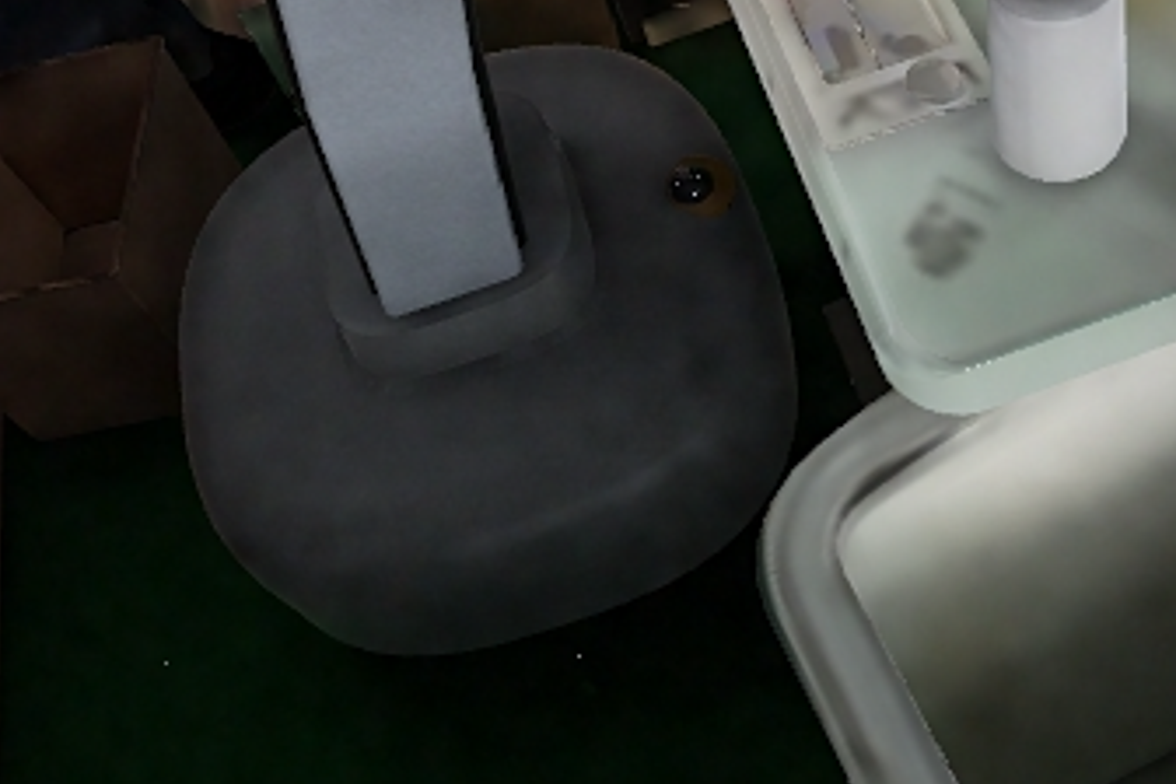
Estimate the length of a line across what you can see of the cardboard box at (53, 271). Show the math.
Actual size: about 42.1 cm
Edge pixels: (15, 423), (110, 46)
Apparent size = sqrt((110 - 15)^2 + (423 - 46)^2) = 389 px
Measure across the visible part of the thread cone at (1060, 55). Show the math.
Actual size: about 5.5 cm
Edge pixels: (990, 58), (1122, 53)
Apparent size = sqrt((1122 - 990)^2 + (58 - 53)^2) = 132 px
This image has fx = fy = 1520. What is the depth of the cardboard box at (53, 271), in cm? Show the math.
Distance from the camera = focal length * actual size / apparent size = 1520 * 42.1 / 389 = 164.5 cm
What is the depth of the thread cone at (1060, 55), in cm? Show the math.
Distance from the camera = focal length * actual size / apparent size = 1520 * 5.5 / 132 = 63.3 cm
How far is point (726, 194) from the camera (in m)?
1.35
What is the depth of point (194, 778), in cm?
141.6
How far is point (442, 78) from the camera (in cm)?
106.7
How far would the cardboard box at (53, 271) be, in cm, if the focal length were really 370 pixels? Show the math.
Distance from the camera = focal length * actual size / apparent size = 370 * 42.1 / 389 = 40.0 cm
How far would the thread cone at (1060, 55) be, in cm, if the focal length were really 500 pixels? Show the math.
Distance from the camera = focal length * actual size / apparent size = 500 * 5.5 / 132 = 20.8 cm
